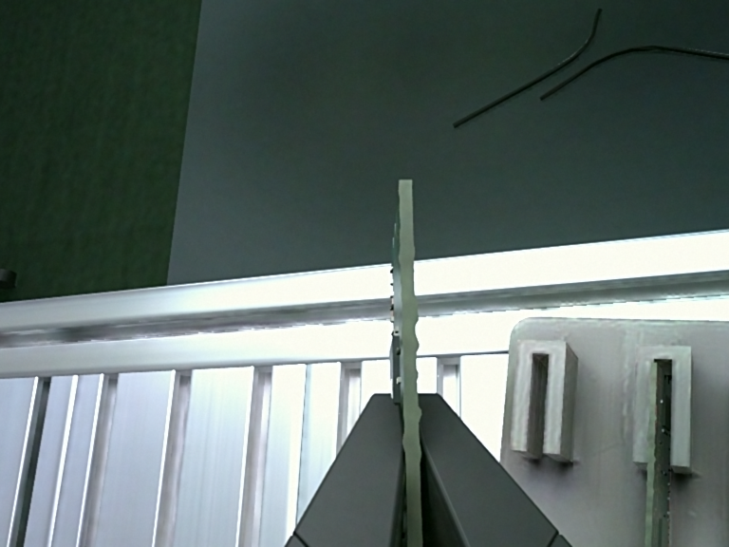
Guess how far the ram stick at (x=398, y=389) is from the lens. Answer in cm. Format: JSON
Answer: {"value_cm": 10.9}
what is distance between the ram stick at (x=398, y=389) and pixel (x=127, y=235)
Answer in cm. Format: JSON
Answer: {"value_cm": 148.1}
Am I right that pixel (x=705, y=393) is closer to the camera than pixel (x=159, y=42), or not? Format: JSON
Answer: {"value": true}
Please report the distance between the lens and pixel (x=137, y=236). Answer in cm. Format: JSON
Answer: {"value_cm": 150.2}
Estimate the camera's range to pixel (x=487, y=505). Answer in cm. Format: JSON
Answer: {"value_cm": 8.6}
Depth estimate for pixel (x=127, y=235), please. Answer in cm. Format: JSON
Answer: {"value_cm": 151.4}
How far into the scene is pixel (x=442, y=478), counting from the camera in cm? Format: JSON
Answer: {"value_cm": 9.1}
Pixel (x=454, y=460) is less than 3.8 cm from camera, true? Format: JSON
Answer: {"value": false}
